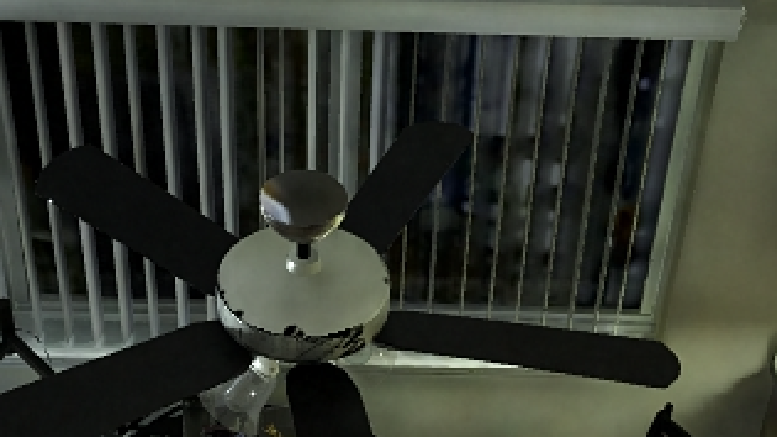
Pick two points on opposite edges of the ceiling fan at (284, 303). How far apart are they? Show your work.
True size: about 28.6 cm
Edges: (217, 294), (387, 318)
Size in pixels = sqrt((387 - 217)^2 + (318 - 294)^2) = 172 px
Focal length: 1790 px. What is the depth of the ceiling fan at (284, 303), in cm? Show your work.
Distance from the camera = focal length * true size / size in pixels = 1790 * 28.6 / 172 = 297.6 cm
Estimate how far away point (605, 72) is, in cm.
425.8
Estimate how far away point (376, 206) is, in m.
3.312
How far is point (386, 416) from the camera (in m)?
5.003
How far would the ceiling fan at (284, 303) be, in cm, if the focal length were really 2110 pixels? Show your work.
Distance from the camera = focal length * true size / size in pixels = 2110 * 28.6 / 172 = 350.8 cm
